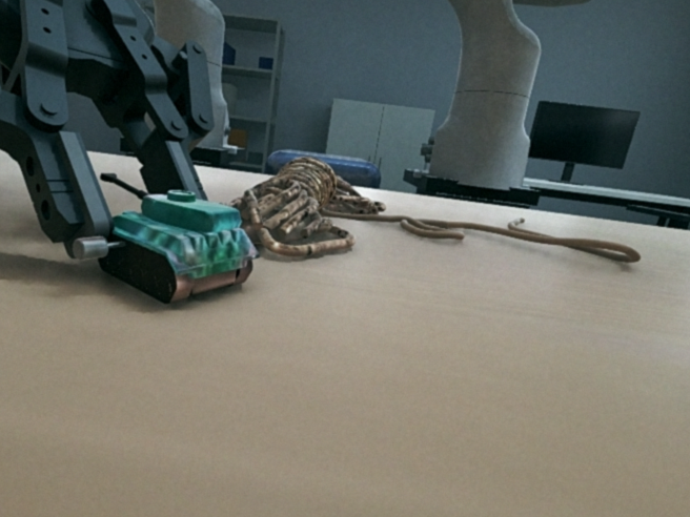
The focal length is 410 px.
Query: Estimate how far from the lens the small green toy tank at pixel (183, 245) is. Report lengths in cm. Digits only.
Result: 11.1
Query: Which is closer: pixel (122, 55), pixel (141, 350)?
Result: pixel (141, 350)
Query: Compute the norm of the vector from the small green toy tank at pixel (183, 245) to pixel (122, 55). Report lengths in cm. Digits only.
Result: 9.8
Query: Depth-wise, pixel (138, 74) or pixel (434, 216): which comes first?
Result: pixel (138, 74)
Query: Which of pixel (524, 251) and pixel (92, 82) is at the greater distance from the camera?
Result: pixel (524, 251)
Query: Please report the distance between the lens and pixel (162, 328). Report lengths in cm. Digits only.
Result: 10.2
